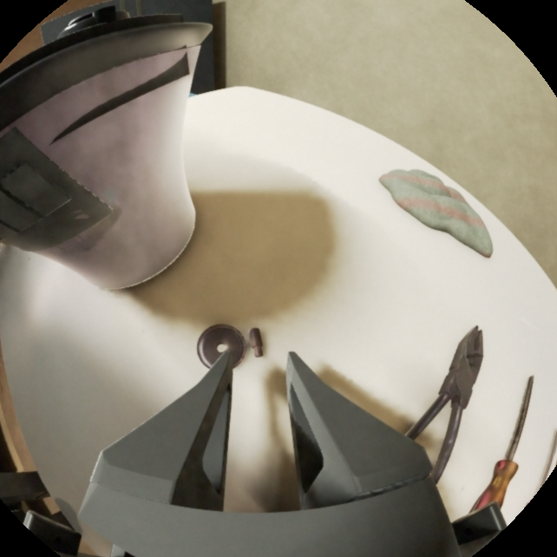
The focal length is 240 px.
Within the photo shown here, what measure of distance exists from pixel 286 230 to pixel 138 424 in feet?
0.591

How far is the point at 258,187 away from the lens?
22.3cm

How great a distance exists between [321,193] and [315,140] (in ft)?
0.438

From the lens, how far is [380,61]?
42.03 inches

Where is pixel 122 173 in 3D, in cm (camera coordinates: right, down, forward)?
(-6.0, -4.2, 7.2)

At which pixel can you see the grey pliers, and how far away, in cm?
(459,391), 12.0 cm

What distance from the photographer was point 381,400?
0.419 ft

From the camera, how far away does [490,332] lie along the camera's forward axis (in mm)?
159

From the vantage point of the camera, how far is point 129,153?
0.223 feet

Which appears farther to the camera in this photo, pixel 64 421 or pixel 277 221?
pixel 277 221

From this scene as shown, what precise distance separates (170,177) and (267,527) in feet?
0.504

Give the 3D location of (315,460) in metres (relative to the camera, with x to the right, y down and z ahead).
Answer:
(0.015, 0.071, 0.073)

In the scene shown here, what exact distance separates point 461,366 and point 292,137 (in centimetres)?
33.2

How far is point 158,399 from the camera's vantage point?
116 mm

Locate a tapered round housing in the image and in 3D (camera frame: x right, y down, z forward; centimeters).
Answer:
[91,196], at (-6.9, -3.1, 6.5)

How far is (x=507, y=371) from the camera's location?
0.453ft

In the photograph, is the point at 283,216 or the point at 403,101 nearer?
the point at 283,216

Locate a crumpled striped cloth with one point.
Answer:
[426, 208]

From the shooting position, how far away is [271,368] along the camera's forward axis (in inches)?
5.31

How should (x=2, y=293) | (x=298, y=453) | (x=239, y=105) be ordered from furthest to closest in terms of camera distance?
(x=239, y=105) > (x=2, y=293) > (x=298, y=453)
